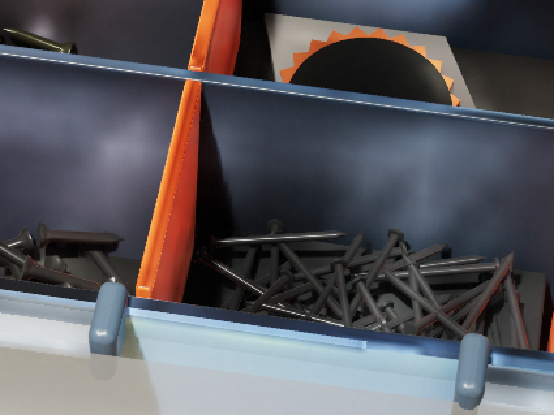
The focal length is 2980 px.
[request] Find the distance between the hardware at pixel (21, 35) and the camera. I need it in cm. Answer in JSON.
[reply] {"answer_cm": 50.7}
[request] So how far away from us is point (404, 370) in this picture (cm)? Answer in JSON.
[reply] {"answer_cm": 41.0}
[request] which one is more distant point (71, 0) or point (170, 305)
Answer in JSON.
[reply] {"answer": "point (71, 0)"}
[request] Need depth of point (369, 83) from the camera. I need it in cm. Answer in JSON.
[reply] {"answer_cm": 48.5}
[request] How far is point (121, 85) from me, looking through this camera (cm)? Answer in JSON.
[reply] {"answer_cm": 44.6}
[request] If I'm looking through this camera, how far away is point (253, 251) (cm)? Answer in JSON.
[reply] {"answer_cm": 45.8}
[request] If I'm looking through this camera, how far away is point (174, 47) (cm)? Answer in JSON.
[reply] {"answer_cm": 50.7}
